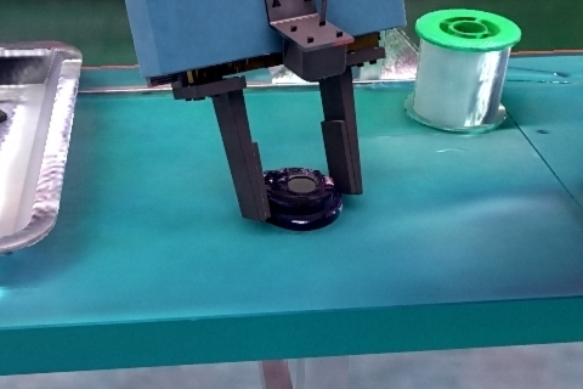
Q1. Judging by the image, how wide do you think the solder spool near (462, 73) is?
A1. 5.6cm

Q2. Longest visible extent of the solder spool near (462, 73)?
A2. 8.4cm

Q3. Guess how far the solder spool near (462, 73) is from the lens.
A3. 53.6cm

